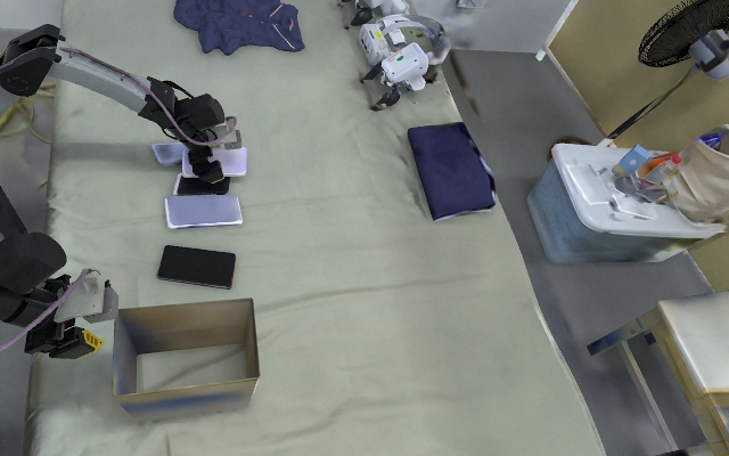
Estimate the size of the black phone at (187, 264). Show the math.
Actual size ≈ 17.0 cm
Edge pixels: (159, 261), (234, 271)
Size in the image = sqrt((234 - 159)^2 + (271 - 261)^2) = 76 px
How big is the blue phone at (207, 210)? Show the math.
Actual size ≈ 17.8 cm
Edge pixels: (165, 213), (240, 209)
Size in the image = sqrt((240 - 165)^2 + (213 - 209)^2) = 75 px
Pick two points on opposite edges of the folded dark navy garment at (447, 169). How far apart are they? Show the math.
Actual size ≈ 19.9 cm
Edge pixels: (420, 178), (484, 159)
Size in the image = sqrt((484 - 420)^2 + (178 - 159)^2) = 67 px
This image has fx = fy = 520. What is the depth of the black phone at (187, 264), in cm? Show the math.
Distance = focal length * actual size / size in the image = 520 * 17.0 / 76 = 116.3 cm
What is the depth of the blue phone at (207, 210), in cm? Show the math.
Distance = focal length * actual size / size in the image = 520 * 17.8 / 75 = 123.4 cm
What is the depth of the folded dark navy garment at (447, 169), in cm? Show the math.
Distance = focal length * actual size / size in the image = 520 * 19.9 / 67 = 154.4 cm
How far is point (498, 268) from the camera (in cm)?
140.6
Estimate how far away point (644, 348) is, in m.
1.943
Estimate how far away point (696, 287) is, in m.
2.164
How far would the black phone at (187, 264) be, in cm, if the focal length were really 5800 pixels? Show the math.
Distance = focal length * actual size / size in the image = 5800 * 17.0 / 76 = 1297.4 cm
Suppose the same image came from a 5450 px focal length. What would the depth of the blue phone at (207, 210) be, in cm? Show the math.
Distance = focal length * actual size / size in the image = 5450 * 17.8 / 75 = 1293.5 cm
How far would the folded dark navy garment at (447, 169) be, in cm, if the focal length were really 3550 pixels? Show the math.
Distance = focal length * actual size / size in the image = 3550 * 19.9 / 67 = 1054.4 cm
